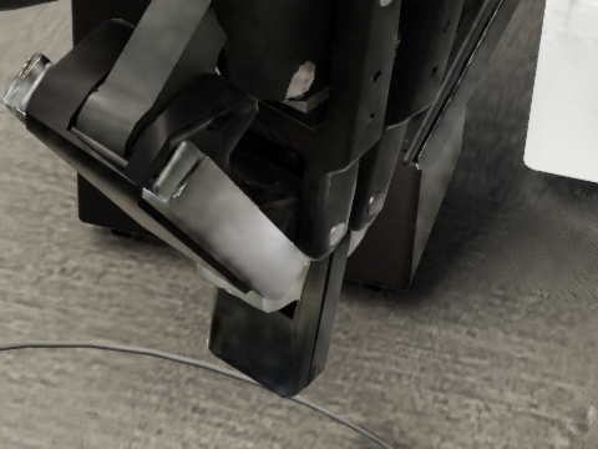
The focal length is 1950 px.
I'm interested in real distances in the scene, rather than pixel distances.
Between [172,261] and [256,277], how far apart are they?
1452mm

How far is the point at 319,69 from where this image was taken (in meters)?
0.319

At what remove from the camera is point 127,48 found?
29.1 centimetres

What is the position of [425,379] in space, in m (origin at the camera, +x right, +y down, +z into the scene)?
(0.107, 0.132, 1.657)

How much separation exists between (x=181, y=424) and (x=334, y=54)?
1309 millimetres

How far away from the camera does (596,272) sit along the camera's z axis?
1779mm

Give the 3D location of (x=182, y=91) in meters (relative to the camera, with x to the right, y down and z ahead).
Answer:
(-0.017, -0.020, 0.292)

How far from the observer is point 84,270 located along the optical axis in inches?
69.06

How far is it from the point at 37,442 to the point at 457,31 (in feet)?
4.141

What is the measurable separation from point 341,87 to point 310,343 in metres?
0.070

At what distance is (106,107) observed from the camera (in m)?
0.288

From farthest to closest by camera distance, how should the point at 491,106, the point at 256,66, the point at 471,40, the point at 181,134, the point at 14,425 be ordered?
the point at 491,106 > the point at 14,425 > the point at 471,40 > the point at 256,66 > the point at 181,134

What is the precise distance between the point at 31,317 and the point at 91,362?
0.079m

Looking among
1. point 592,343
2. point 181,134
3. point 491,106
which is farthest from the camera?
point 491,106

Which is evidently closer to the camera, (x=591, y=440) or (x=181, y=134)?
(x=181, y=134)

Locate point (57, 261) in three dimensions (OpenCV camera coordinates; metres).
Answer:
(-0.218, 0.033, 1.762)

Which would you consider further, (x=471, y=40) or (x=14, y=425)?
(x=14, y=425)

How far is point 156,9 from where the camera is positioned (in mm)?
291

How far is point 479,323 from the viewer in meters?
1.717

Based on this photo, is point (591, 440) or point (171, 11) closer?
point (171, 11)

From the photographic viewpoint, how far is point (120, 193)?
0.286 meters

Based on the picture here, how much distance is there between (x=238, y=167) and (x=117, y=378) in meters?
1.315

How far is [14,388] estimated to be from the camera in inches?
64.16
